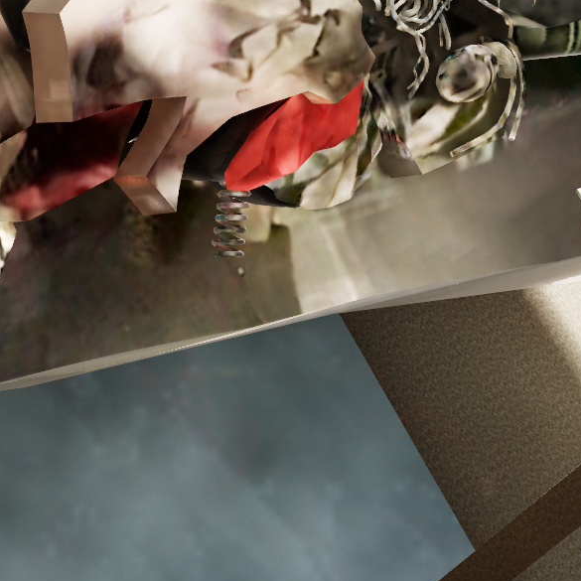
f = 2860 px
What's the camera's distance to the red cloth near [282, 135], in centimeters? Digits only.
244
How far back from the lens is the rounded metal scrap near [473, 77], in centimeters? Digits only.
273
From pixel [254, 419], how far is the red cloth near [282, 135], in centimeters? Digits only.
71
